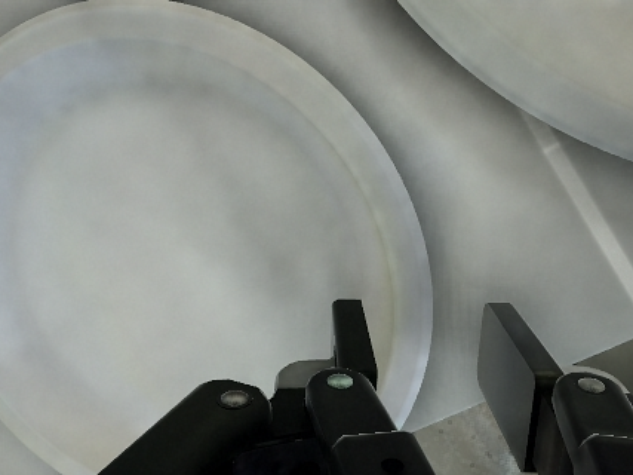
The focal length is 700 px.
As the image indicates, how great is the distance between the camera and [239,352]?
0.20 metres

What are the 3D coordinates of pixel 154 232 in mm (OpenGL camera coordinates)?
(-45, 1, -193)

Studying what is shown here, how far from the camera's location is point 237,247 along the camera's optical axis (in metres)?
0.19

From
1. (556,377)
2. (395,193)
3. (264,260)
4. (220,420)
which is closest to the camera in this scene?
(220,420)

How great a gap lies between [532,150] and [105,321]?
0.425 feet

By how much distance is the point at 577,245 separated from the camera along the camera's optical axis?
0.17 metres

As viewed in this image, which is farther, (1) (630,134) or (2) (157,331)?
(2) (157,331)

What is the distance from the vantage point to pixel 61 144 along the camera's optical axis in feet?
0.63

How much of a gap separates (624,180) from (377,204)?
0.185 feet

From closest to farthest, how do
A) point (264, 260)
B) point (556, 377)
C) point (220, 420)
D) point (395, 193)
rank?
point (220, 420)
point (556, 377)
point (395, 193)
point (264, 260)

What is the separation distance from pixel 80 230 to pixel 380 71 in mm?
97

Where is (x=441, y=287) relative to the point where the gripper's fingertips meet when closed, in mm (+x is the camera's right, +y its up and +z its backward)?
(7, 11, -9)

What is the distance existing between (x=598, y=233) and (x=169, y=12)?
0.11 meters

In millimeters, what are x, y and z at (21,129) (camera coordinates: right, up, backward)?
(-81, 30, -191)

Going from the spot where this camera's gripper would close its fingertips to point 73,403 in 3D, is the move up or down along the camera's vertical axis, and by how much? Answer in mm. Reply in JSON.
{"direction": "down", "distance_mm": 28}

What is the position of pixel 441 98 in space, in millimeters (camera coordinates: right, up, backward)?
(29, 33, -164)

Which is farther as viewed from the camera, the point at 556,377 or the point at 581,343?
the point at 581,343

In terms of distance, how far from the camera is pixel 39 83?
0.591ft

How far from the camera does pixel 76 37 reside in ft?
0.55

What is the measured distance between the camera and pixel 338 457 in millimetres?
98

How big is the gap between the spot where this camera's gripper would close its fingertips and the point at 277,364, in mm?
46

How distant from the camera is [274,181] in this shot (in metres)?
0.18

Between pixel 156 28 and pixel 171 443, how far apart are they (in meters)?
0.10

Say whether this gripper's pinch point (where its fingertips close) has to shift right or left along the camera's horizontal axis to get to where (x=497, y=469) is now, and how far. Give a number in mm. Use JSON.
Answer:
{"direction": "right", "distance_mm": 76}

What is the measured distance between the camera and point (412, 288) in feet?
0.55

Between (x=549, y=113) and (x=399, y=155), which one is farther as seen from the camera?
(x=399, y=155)

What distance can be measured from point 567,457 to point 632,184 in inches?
2.69
